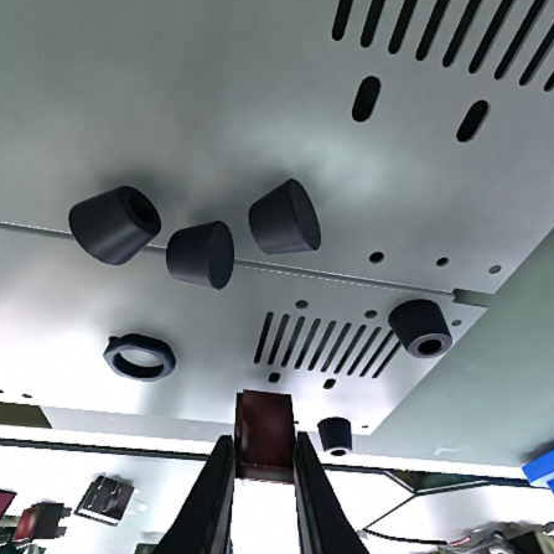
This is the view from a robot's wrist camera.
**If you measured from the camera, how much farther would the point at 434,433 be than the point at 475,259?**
~112 millimeters.

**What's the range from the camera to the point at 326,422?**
~158 millimeters.

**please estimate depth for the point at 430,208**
~72 millimeters.

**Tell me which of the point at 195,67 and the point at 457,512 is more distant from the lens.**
The point at 457,512.

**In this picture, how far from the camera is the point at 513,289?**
~107 millimeters.

